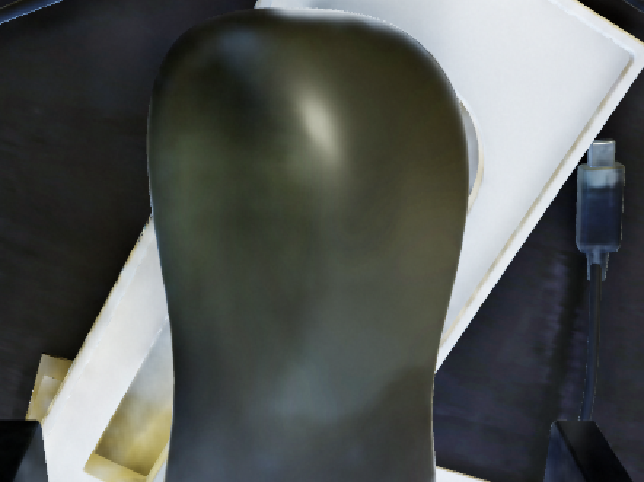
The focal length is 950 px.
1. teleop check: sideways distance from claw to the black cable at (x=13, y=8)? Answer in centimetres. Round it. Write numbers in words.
Seven centimetres left.
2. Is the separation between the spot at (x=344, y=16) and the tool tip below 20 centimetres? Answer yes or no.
Yes.
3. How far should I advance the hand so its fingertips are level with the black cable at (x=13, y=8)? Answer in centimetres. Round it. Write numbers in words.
Nine centimetres.
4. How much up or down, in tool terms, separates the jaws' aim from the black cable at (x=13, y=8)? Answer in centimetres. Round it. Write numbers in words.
Seven centimetres up.
